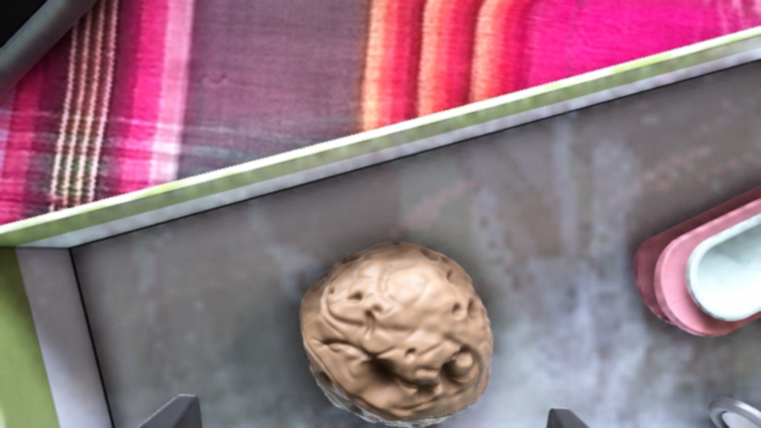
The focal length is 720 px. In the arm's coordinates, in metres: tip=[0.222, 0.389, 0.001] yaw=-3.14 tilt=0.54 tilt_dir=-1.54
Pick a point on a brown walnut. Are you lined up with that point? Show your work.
Brown walnut: pixel (427, 327)
Where the gripper would land: (374, 421)
Gap right in the image ≈ 0.007 m
Gap up in the image ≈ 0.016 m
Image right, in the arm's axes = (cos(yaw), sin(yaw)) = (cos(-3.14), sin(-3.14)) = (-1.000, -0.002)
Image up, in the arm's axes = (-sin(yaw), cos(yaw)) = (0.002, -1.000)
Move = gap right × image right + gap up × image up = 0.007 × (-1.000, -0.002) + 0.016 × (0.002, -1.000) = (-0.007, -0.016) m
Goal = tip + move = (0.222, 0.389) + (-0.007, -0.016) = (0.215, 0.373) m
Distance to move = √((-0.007)² + (-0.016)²) = 0.017 m
Lined up (within 0.02 m)? 0.017 < 0.02, so yes
